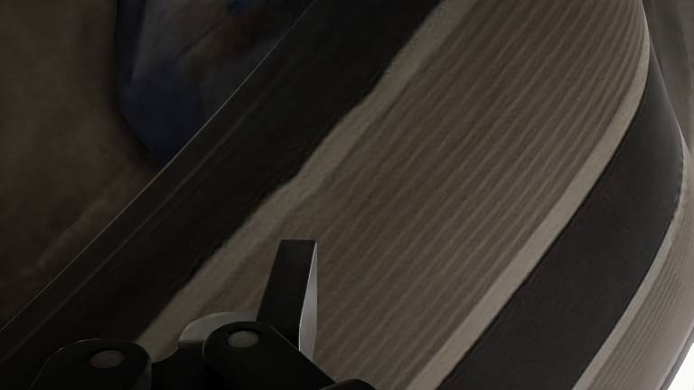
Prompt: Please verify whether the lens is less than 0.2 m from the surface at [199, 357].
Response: Yes

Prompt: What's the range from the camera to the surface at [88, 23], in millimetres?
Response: The camera is 362 mm from the surface at [88, 23].

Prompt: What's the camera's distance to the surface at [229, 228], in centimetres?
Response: The camera is 30.0 cm from the surface at [229, 228].

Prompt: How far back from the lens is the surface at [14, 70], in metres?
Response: Looks like 0.340 m.

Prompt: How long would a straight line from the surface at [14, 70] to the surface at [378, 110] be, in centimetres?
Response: It comes to 15.7 cm.

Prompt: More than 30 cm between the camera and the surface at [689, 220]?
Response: Yes

